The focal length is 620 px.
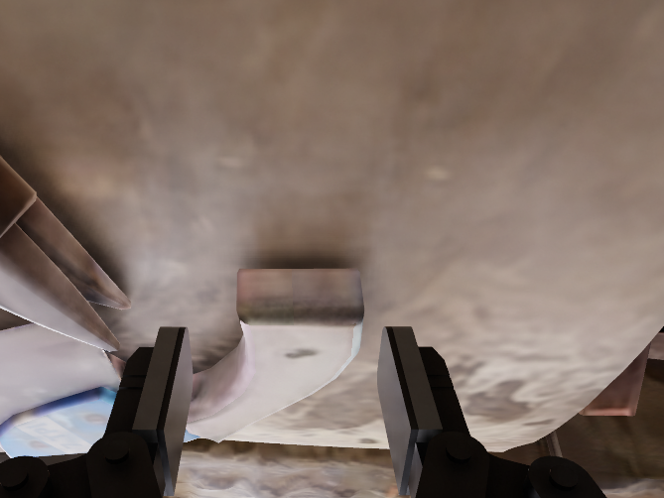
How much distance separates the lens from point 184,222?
0.582 ft

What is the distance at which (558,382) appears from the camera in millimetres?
241

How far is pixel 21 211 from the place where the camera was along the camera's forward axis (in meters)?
0.15

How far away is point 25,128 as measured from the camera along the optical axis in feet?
0.52

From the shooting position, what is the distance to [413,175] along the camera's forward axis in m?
0.17

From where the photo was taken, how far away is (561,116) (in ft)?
0.54

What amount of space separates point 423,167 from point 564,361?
0.343 feet

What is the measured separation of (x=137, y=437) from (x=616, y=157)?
0.14 meters

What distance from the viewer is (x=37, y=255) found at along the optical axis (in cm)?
15.3

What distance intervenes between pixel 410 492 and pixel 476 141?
8.8 centimetres

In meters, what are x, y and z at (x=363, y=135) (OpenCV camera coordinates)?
(0.007, -0.028, 0.163)

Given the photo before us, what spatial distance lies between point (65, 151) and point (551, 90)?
124 millimetres

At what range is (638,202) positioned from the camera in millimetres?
181

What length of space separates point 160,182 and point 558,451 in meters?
0.59

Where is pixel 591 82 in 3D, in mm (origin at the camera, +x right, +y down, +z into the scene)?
(61, -39, 160)

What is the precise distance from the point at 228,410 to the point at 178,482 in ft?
1.76

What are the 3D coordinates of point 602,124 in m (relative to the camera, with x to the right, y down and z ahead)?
(0.067, -0.030, 0.166)

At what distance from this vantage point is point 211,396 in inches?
8.42
